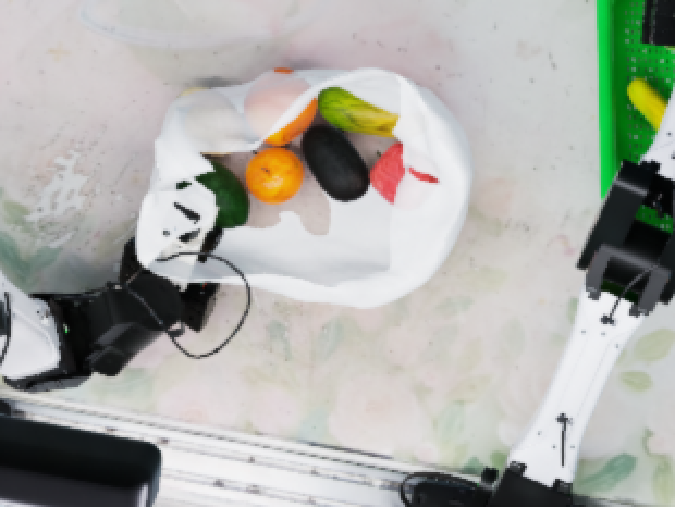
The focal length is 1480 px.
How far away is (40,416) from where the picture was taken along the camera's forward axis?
1.563 meters

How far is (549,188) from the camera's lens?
63.88 inches

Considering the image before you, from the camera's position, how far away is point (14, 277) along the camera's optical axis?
159.6cm

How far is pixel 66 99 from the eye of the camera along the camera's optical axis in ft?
5.424

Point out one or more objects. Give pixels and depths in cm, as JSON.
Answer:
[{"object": "white bag", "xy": [410, 251], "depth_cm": 144.5}, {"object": "dark avocado", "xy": [327, 159], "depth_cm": 158.1}]

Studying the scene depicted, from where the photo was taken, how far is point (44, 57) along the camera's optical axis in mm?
1667

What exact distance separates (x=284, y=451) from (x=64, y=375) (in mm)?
255

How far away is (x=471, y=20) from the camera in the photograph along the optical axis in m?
1.681

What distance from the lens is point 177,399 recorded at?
1.557 m

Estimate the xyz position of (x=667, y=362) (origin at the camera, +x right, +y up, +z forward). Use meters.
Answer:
(0.354, -0.117, 1.565)

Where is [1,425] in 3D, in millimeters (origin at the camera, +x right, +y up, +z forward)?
(-137, -71, 633)

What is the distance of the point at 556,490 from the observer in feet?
4.448
